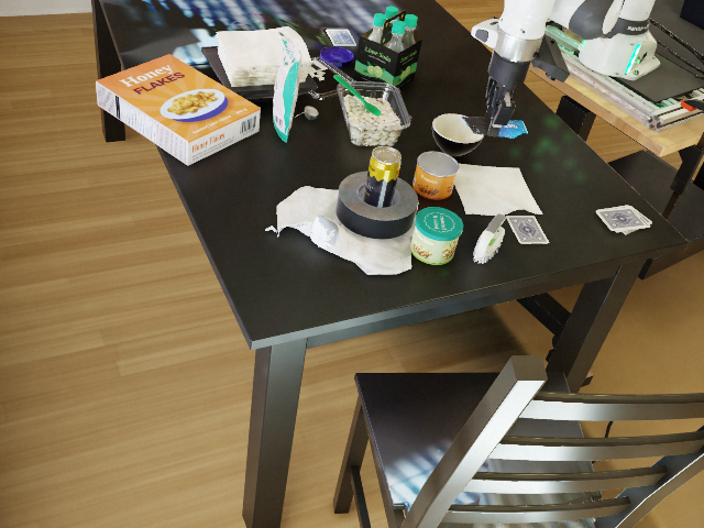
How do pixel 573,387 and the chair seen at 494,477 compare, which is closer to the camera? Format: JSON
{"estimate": "chair seen at 494,477"}
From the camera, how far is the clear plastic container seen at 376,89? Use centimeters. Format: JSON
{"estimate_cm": 183}
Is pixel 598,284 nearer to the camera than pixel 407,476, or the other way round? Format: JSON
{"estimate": "pixel 407,476"}
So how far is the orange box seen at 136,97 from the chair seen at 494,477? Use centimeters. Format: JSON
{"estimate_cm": 105}
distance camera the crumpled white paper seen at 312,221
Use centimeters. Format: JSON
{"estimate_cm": 152}
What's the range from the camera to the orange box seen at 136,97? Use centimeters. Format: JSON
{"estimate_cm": 165}
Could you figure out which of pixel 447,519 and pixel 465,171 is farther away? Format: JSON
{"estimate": "pixel 465,171"}
